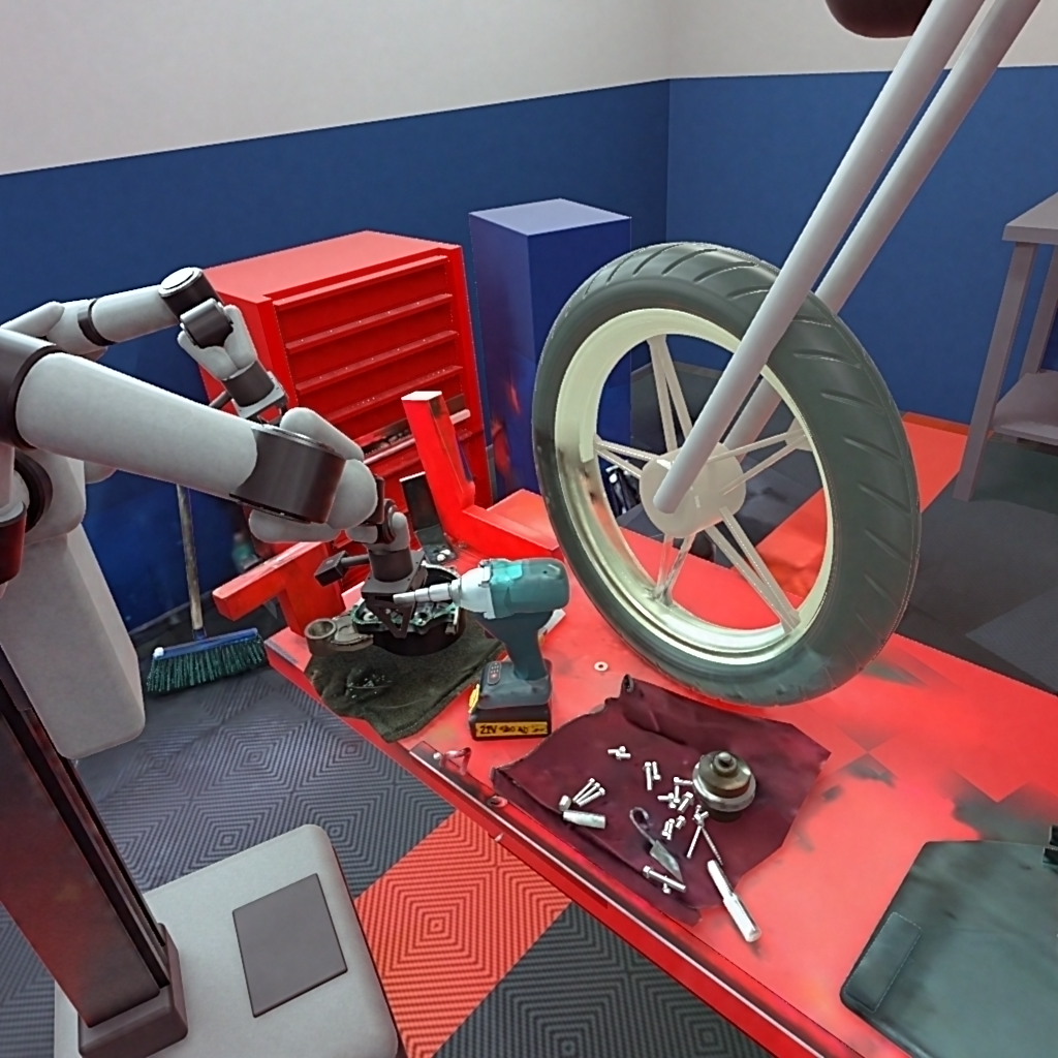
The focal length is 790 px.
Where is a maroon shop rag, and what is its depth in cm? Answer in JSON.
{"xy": [638, 723], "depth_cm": 103.9}
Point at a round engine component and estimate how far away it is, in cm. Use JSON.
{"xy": [711, 781], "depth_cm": 87.7}
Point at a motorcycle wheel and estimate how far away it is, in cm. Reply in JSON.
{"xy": [874, 521], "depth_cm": 75.8}
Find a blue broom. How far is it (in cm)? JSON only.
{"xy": [191, 585], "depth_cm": 204.2}
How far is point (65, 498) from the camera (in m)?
0.75
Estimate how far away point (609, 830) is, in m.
0.91
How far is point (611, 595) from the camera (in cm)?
114.9
